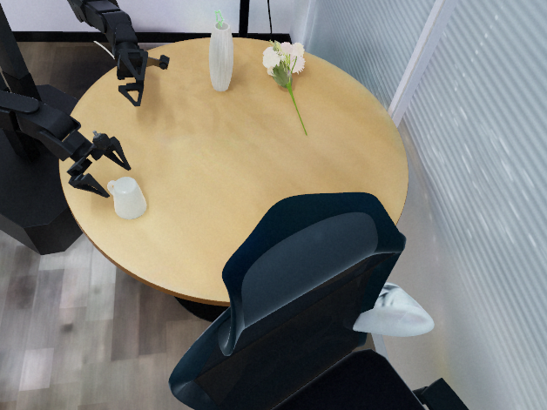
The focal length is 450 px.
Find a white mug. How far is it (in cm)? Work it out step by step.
Pixel: (133, 201)
Endpoints: (120, 177), (134, 218)
Span in pixels = √((134 − 120)² + (218 − 177)²) = 43 px
True span ≈ 10.8 cm
Distance = focal length × true span ÷ span in pixels = 450 × 10.8 ÷ 43 = 113.0 cm
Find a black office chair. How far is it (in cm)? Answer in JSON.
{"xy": [241, 369], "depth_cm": 89.1}
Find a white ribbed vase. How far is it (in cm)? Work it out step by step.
Pixel: (217, 51)
Endpoints: (221, 26), (221, 91)
Span in pixels = 91 − 26 = 65 px
True span ≈ 19.8 cm
Distance = focal length × true span ÷ span in pixels = 450 × 19.8 ÷ 65 = 137.1 cm
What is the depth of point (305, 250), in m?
0.68
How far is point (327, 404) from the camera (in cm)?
99.6
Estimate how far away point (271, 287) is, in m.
0.67
